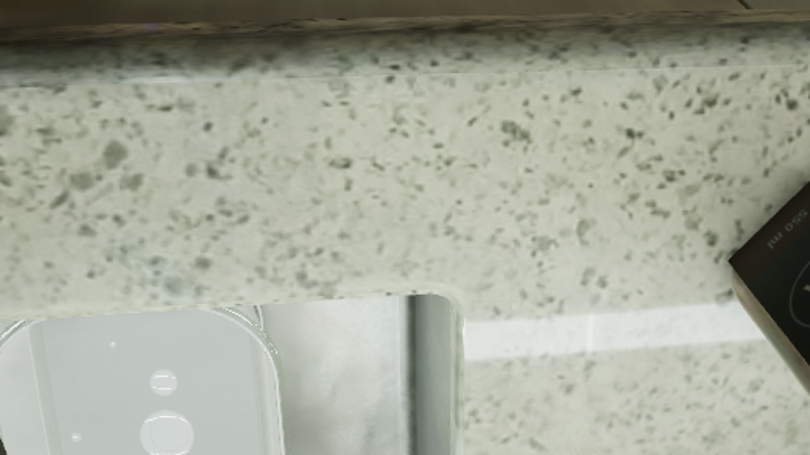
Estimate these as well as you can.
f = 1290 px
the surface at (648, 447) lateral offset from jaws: 70 millimeters to the right
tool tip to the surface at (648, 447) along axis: 240 millimeters
